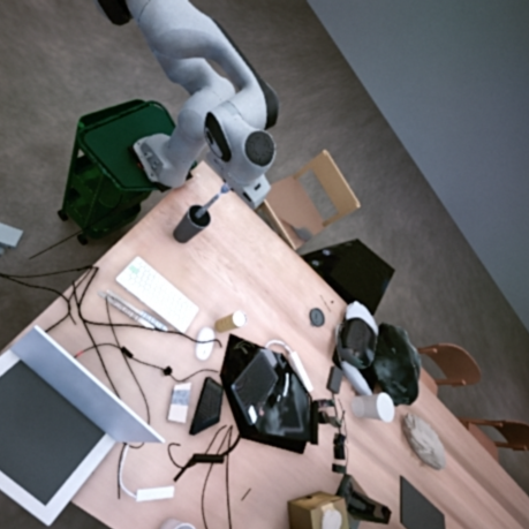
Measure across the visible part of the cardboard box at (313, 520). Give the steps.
True size: about 19.2 cm
Endpoints: (289, 524), (346, 515)
Size in pixels = sqrt((346 - 289)^2 + (524 - 515)^2) = 58 px
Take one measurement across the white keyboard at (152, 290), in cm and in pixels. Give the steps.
True size: about 27.2 cm
Endpoints: (126, 268), (189, 322)
Size in pixels = sqrt((189 - 126)^2 + (322 - 268)^2) = 83 px
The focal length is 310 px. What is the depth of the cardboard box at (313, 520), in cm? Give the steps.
Depth = focal length * true size / size in pixels = 310 * 19.2 / 58 = 102.6 cm
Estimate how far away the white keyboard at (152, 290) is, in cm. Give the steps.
Depth = focal length * true size / size in pixels = 310 * 27.2 / 83 = 101.6 cm
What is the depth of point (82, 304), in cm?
90.6
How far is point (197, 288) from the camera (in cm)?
112.7
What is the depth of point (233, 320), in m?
1.01
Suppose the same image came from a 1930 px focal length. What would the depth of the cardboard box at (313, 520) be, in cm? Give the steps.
Depth = focal length * true size / size in pixels = 1930 * 19.2 / 58 = 638.9 cm
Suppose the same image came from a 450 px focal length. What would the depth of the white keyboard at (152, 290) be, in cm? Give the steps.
Depth = focal length * true size / size in pixels = 450 * 27.2 / 83 = 147.5 cm
